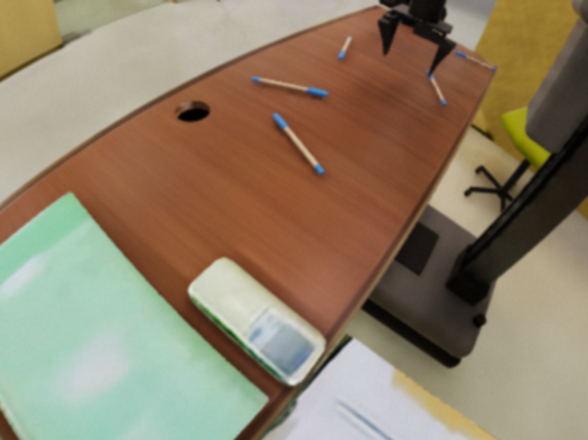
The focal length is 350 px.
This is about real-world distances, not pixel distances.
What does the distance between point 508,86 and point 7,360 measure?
7.512 ft

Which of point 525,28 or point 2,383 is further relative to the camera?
point 525,28

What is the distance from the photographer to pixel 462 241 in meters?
1.172

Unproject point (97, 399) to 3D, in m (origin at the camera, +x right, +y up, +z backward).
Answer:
(-0.179, -0.164, -0.253)

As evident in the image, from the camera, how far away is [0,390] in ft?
0.744

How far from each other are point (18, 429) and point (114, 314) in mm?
161

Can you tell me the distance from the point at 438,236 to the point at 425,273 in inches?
6.52

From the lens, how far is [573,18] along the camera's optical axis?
1170mm

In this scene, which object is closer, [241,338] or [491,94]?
[241,338]

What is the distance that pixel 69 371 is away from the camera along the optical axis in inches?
10.26

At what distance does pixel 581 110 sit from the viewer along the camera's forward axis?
0.489m

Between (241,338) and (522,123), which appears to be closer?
(241,338)

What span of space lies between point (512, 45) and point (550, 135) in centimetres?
141.3

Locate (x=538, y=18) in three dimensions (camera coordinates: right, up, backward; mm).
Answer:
(1296, 1068, -1310)

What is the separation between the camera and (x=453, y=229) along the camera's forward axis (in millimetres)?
1197

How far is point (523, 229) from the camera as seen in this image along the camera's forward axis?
2.523 ft

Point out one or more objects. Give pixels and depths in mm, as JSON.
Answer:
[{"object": "green folder", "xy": [71, 345], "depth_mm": 276}]

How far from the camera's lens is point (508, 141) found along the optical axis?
1.862 m
